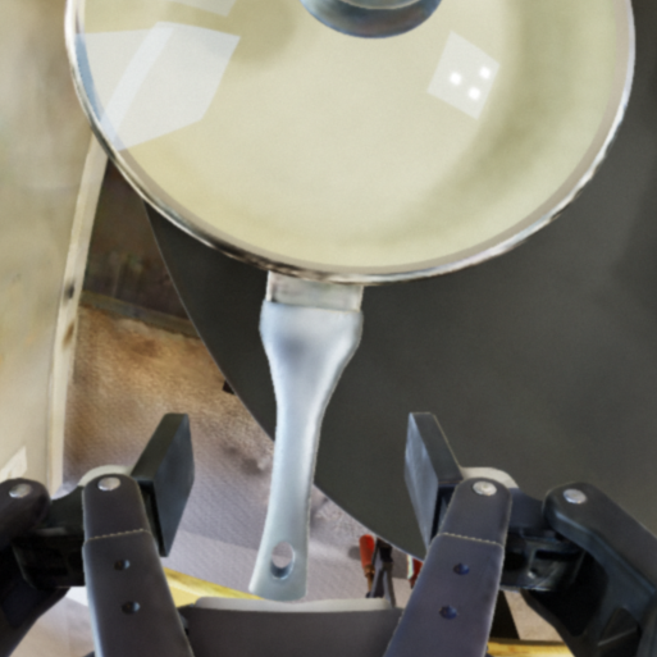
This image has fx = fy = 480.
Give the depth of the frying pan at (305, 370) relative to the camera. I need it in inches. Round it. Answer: 9 inches
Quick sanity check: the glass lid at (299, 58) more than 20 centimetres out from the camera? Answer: No
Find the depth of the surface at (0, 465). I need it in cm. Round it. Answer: 83 centimetres
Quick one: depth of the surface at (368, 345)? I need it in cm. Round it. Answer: 30 centimetres
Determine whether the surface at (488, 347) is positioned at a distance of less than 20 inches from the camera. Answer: Yes
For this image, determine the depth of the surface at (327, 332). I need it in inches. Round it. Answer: 9 inches
